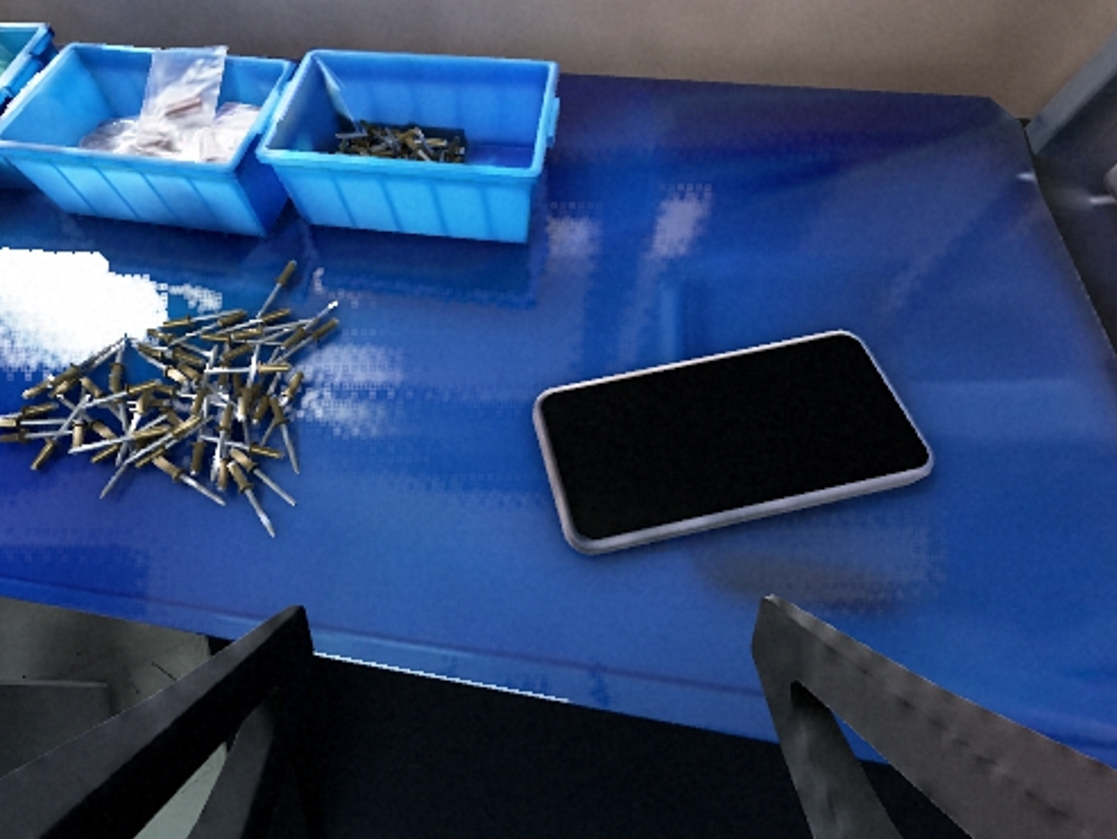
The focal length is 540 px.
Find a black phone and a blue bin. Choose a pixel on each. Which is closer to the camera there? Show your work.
Black phone: pixel (683, 468), depth ≈ 23.7 cm
Blue bin: pixel (399, 94), depth ≈ 32.9 cm
Comparison: 23.7 < 32.9
Answer: black phone
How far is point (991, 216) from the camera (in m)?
0.311
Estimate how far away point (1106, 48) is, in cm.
35.1
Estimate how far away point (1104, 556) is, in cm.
22.6
